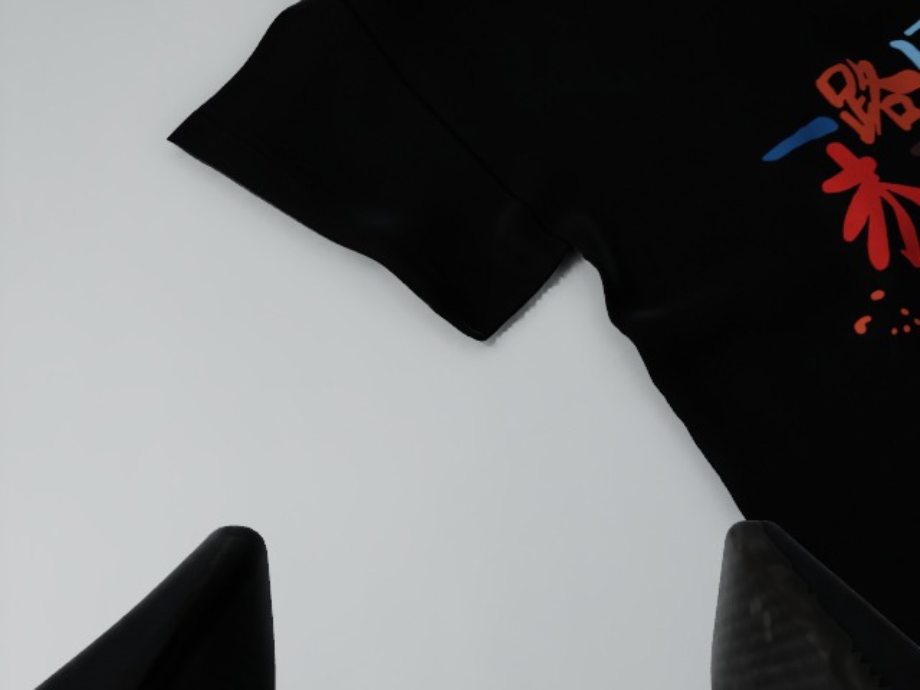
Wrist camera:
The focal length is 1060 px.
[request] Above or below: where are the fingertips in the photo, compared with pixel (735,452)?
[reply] In the photo, the fingertips are below pixel (735,452).
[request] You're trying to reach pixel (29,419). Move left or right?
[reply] Going by the photo, left.
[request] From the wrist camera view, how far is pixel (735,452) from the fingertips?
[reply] Around 30.0 centimetres to pixel (735,452).
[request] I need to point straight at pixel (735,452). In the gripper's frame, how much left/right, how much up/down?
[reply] In the gripper frame, pointing the fingers straight at pixel (735,452) calls for a shift of 10.1 centimetres to the right and 12.2 centimetres down.
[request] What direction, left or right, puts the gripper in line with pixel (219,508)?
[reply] It's left for pixel (219,508).
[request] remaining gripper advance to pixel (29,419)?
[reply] Looks like 27.6 centimetres.
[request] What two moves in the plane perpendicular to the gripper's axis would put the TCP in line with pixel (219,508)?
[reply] The gripper should go 9.4 centimetres to the left and 14.1 centimetres down.
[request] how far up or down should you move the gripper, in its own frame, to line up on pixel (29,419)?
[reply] The TCP, moving up or down in the gripper frame to center on pixel (29,419), needs to go 11.9 centimetres down.
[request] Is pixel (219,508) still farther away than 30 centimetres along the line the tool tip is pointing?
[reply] no
